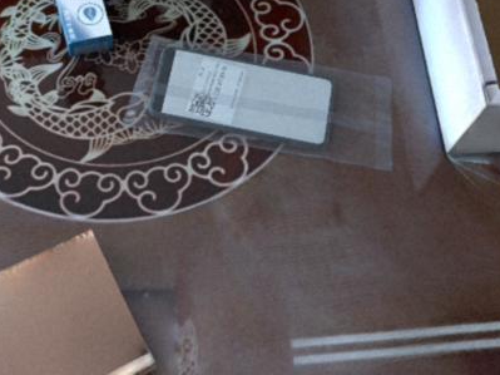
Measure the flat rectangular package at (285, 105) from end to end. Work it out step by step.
Actual size ≈ 24.3 cm
Endpoints: (136, 80), (390, 123)
Apparent size = √((390 - 136)² + (123 - 80)²) = 258 px
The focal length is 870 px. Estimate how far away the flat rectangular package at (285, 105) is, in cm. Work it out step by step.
Depth = focal length · actual size / apparent size = 870 · 24.3 / 258 = 81.9 cm
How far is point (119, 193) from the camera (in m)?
0.776
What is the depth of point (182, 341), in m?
0.721
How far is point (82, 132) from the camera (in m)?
0.800
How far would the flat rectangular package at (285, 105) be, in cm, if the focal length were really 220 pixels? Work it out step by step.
Depth = focal length · actual size / apparent size = 220 · 24.3 / 258 = 20.7 cm
